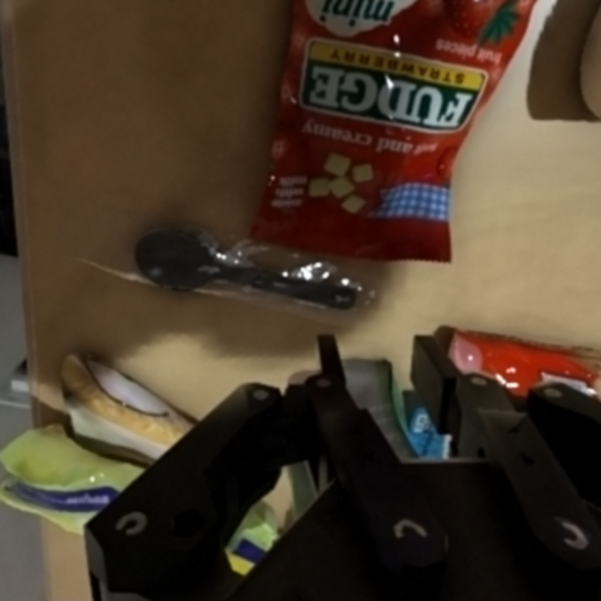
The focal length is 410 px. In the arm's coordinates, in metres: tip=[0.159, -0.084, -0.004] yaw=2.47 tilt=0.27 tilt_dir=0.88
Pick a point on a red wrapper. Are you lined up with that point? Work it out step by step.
Red wrapper: pixel (389, 128)
Spot straight below the gripper: (351, 261)
Error right in the image: about 0.009 m
Error up in the image: about 0.080 m
Image right, in the arm's axes = (cos(yaw), sin(yaw)) = (cos(2.47), sin(2.47)) = (-0.783, 0.622)
Image up, in the arm's axes = (-sin(yaw), cos(yaw)) = (-0.622, -0.783)
Move = error right * image right + error up * image up = 0.009 * (-0.783, 0.622) + 0.080 * (-0.622, -0.783) = (-0.057, -0.057) m
Goal = tip + move = (0.159, -0.084) + (-0.057, -0.057) = (0.102, -0.141) m
Distance to move = sqrt((-0.057)^2 + (-0.057)^2) = 0.081 m
Lined up (within 0.02 m)? 0.081 >= 0.02, so no
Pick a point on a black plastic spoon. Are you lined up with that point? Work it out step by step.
Black plastic spoon: pixel (157, 261)
Spot straight below the gripper: (351, 261)
Error right in the image: about -0.111 m
Error up in the image: about 0.006 m
Image right, in the arm's axes = (cos(yaw), sin(yaw)) = (cos(2.47), sin(2.47)) = (-0.783, 0.622)
Image up, in the arm's axes = (-sin(yaw), cos(yaw)) = (-0.622, -0.783)
Move = error right * image right + error up * image up = -0.111 * (-0.783, 0.622) + 0.006 * (-0.622, -0.783) = (0.083, -0.074) m
Goal = tip + move = (0.159, -0.084) + (0.083, -0.074) = (0.242, -0.158) m
Distance to move = sqrt(0.083^2 + (-0.074)^2) = 0.111 m
Lined up (within 0.02 m)? 0.111 >= 0.02, so no
